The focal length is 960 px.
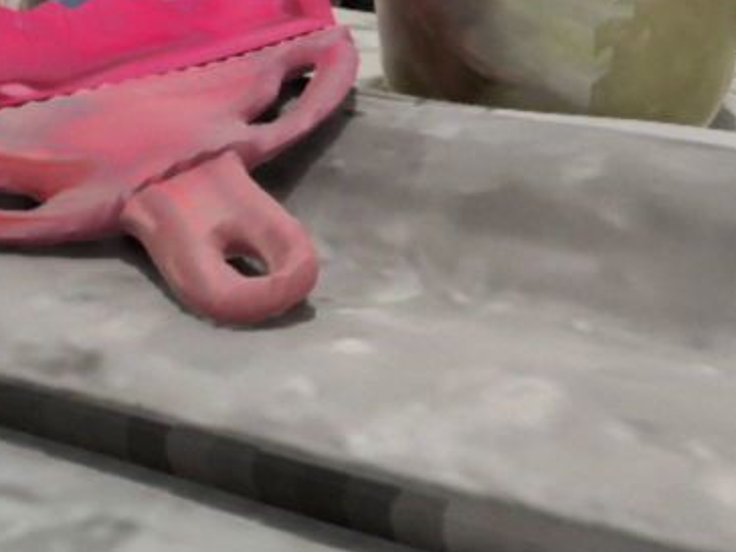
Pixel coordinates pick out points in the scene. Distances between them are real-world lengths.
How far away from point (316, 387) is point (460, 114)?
13.8 cm

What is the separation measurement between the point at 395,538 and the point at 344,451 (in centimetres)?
1.9

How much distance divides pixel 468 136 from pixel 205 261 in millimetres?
101

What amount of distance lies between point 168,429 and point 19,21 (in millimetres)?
198

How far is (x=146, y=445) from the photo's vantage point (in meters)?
0.20

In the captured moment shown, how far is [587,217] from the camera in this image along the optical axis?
25.9cm

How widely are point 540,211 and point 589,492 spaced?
0.11 meters

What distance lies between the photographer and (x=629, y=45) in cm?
33.8

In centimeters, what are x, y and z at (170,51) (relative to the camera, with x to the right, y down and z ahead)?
(-6.4, -7.5, 33.0)

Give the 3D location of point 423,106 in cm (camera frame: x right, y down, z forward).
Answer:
(1.9, -5.8, 32.2)

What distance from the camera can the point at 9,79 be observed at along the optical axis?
0.32 meters

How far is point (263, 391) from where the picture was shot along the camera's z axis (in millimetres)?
208

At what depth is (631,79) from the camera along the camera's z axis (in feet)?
1.14

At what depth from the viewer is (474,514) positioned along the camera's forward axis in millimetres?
174

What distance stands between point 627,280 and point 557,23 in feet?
0.42

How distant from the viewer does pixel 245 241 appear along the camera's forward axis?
250 mm

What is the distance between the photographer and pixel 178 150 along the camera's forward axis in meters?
0.28

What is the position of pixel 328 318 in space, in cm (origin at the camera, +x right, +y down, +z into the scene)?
(-0.9, 1.0, 23.8)
